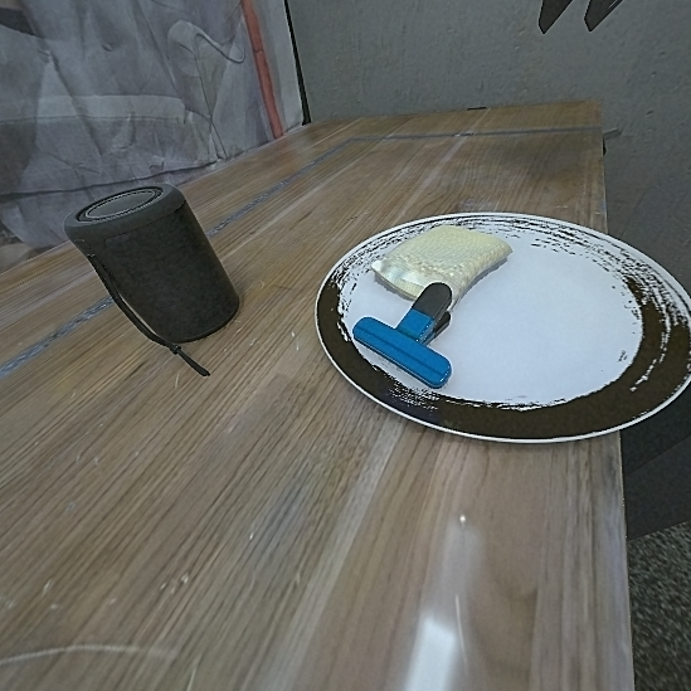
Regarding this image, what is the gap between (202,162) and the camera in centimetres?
67.8

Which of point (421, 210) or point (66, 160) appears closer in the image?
point (421, 210)

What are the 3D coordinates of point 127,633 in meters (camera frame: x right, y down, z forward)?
(-0.096, 0.129, 0.130)

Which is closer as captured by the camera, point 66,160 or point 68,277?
point 68,277

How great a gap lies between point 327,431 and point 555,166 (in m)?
0.49

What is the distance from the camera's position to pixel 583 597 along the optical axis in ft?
0.35

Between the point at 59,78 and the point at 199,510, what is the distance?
689mm

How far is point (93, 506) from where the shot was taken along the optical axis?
17.5cm

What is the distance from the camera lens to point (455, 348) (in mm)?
203

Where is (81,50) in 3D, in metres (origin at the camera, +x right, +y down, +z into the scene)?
(-0.404, -0.455, 0.487)

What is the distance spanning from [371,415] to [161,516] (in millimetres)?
130

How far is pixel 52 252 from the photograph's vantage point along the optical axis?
0.49 meters

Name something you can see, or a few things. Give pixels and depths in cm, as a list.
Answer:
- black speaker (154, 251): 21.0 cm
- pale yellow sponge (461, 258): 23.2 cm

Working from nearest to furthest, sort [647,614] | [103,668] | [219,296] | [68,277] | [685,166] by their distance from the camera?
1. [103,668]
2. [219,296]
3. [68,277]
4. [685,166]
5. [647,614]

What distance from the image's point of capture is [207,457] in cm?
18.4

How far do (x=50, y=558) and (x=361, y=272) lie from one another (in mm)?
282

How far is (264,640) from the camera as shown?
11.9 cm

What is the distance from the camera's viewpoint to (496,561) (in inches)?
4.74
